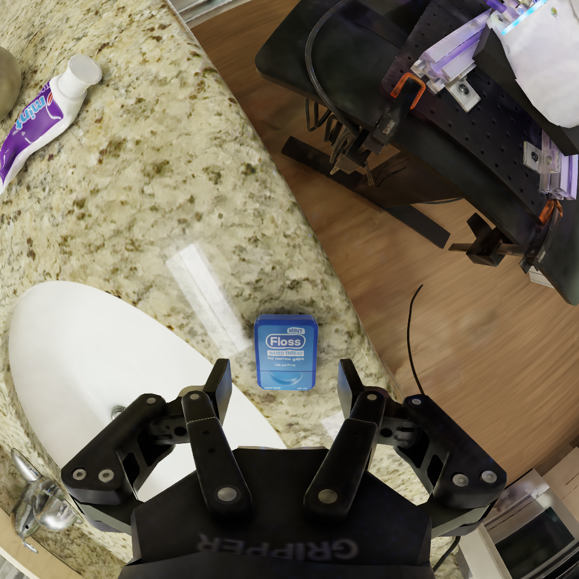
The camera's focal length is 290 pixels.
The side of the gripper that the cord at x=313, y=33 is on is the right.
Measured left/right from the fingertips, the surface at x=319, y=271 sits two centimetres right.
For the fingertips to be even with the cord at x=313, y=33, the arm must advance twelve centimetres.
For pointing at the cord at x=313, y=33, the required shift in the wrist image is up.
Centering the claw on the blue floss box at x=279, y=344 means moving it zero centimetres left and one centimetre up.
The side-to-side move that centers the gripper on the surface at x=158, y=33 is ten centimetres left.
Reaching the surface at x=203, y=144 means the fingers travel five centimetres left, fourteen centimetres up and three centimetres forward.
